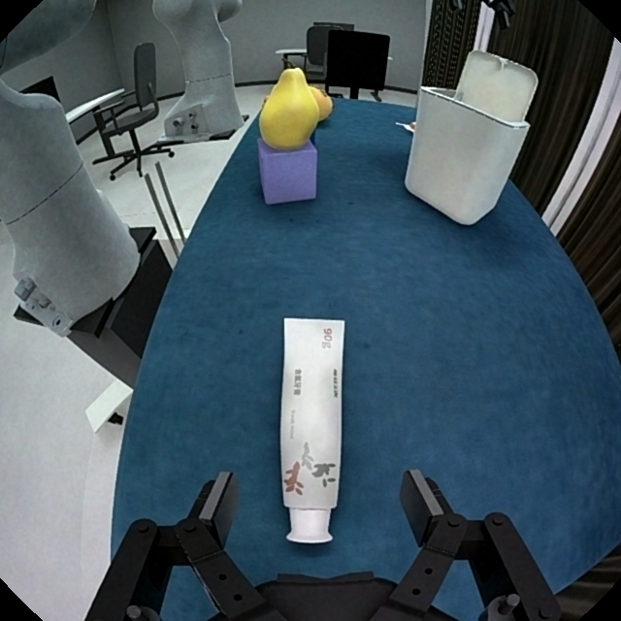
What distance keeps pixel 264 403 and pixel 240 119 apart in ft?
2.10

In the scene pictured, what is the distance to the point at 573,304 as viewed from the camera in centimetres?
27.9

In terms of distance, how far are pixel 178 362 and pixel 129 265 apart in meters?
0.14

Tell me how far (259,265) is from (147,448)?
0.700 ft

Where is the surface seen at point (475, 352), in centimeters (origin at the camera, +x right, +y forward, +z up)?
(16.1, 24.1, -4.1)

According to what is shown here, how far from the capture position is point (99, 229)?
0.756 feet

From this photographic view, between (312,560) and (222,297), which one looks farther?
(222,297)

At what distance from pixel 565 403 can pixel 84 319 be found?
0.53 metres

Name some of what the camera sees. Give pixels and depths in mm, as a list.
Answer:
- purple cube block (281,166): 321 mm
- white toothpaste tube (302,435): 179 mm
- white bin (488,134): 236 mm
- yellow fruit (281,110): 261 mm

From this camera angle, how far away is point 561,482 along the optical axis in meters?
0.16

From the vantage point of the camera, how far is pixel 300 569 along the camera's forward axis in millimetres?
140

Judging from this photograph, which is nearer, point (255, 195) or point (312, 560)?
point (312, 560)

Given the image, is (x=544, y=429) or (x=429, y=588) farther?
(x=544, y=429)

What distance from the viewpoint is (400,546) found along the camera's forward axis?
14.8cm

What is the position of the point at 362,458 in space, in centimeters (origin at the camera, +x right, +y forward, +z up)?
(3.9, 19.0, -11.1)

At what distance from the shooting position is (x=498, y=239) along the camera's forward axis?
34.4cm

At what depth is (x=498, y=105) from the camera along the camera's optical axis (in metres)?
0.27

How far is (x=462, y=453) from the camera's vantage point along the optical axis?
0.19 metres
